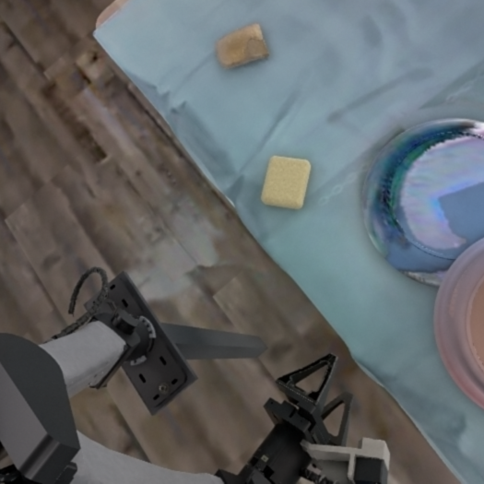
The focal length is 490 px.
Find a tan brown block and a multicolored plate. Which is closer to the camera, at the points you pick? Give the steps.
Tan brown block: at (235, 45), depth ~ 83.5 cm
Multicolored plate: at (442, 214), depth ~ 66.6 cm
Comparison: 66.6 < 83.5
Closer to the camera: multicolored plate
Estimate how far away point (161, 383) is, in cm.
71.7
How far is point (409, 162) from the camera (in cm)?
69.6
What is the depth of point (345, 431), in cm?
61.2
